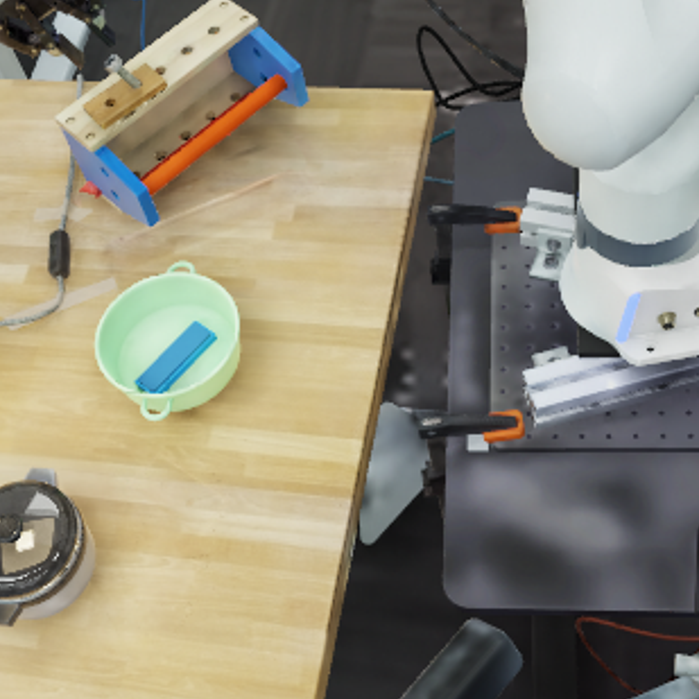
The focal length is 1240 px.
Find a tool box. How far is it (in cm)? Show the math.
Location: (263, 73)
Edge pixels: (79, 191), (271, 36)
Span in pixels = √((271 - 79)² + (191 - 36)²) = 247 px
Actual span ≈ 29.0 cm
Depth = focal length × actual span / span in pixels = 1240 × 29.0 / 247 = 145.6 cm
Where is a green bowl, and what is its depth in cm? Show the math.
Location: (143, 317)
Edge pixels: (122, 391), (223, 289)
Span in pixels = √((223 - 122)² + (391 - 289)²) = 144 px
Actual span ≈ 15.5 cm
Depth = focal length × actual span / span in pixels = 1240 × 15.5 / 144 = 133.5 cm
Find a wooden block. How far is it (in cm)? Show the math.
Location: (130, 96)
Edge pixels: (92, 117), (157, 74)
Span in pixels = √((157 - 92)² + (117 - 74)²) = 78 px
Actual span ≈ 8.8 cm
Depth = focal length × actual span / span in pixels = 1240 × 8.8 / 78 = 139.9 cm
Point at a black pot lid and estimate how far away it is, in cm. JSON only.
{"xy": [7, 525], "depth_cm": 115.4}
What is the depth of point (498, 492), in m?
1.194
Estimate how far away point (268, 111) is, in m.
1.507
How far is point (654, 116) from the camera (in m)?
0.877
